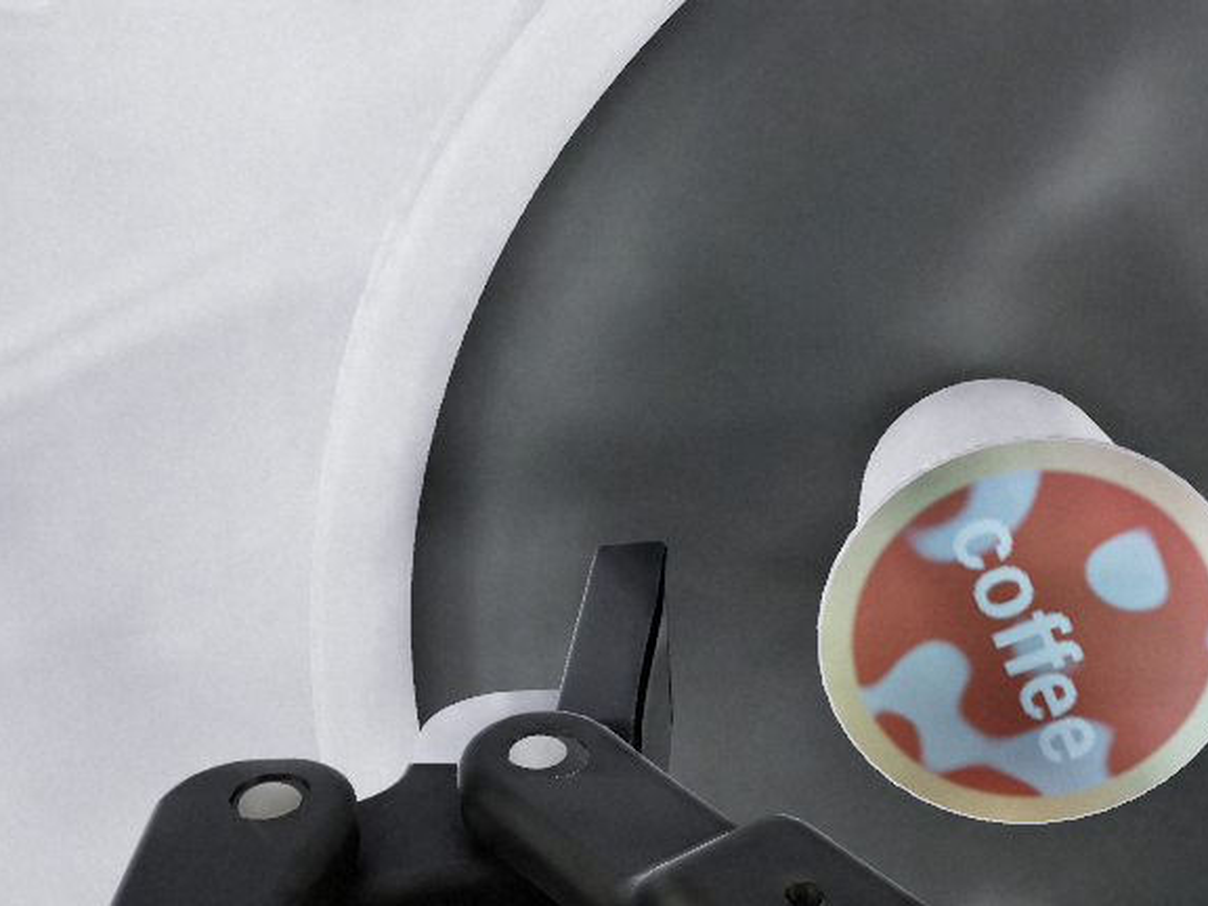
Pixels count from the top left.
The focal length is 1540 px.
In this image, the depth of the small white cup at <999, 691> is roughly 18.4 cm.
The real-world width of the small white cup at <999, 691> is close to 5.1 cm.
